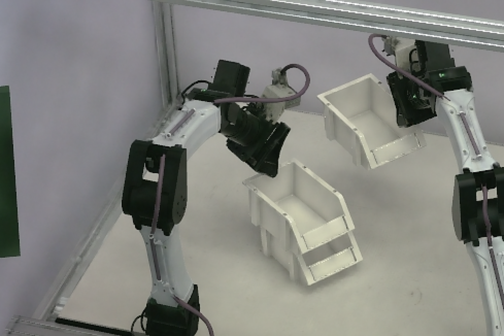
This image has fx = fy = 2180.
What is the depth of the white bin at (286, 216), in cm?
408.4
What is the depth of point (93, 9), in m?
4.055
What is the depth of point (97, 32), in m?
4.094
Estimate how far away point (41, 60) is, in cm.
386.0
